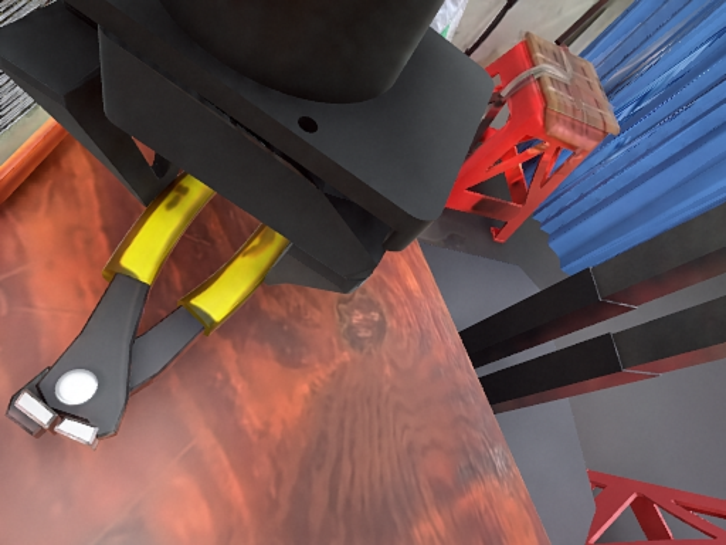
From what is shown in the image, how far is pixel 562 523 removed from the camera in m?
0.814

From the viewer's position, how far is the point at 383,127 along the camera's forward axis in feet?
0.295

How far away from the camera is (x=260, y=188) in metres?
0.094

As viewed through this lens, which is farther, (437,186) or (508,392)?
(508,392)

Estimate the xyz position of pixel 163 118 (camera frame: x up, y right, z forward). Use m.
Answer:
(0.032, -0.041, 0.088)

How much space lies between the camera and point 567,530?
81.3cm

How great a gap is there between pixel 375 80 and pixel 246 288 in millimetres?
97

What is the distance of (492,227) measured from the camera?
1468 millimetres

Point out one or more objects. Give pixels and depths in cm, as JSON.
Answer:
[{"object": "yellow handled pliers", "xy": [94, 398], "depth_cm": 12.5}, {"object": "red plastic stool", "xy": [546, 70], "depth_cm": 104.2}]

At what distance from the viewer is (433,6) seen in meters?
0.077

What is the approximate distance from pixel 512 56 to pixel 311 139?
124.5 centimetres

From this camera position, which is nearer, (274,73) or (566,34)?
(274,73)

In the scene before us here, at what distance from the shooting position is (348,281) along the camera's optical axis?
0.103 m

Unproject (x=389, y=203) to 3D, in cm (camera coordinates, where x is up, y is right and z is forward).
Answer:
(1.3, 0.5, 8.2)

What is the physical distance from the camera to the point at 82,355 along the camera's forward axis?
12.8cm

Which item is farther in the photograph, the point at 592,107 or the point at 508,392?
the point at 592,107

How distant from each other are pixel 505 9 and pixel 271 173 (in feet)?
4.035
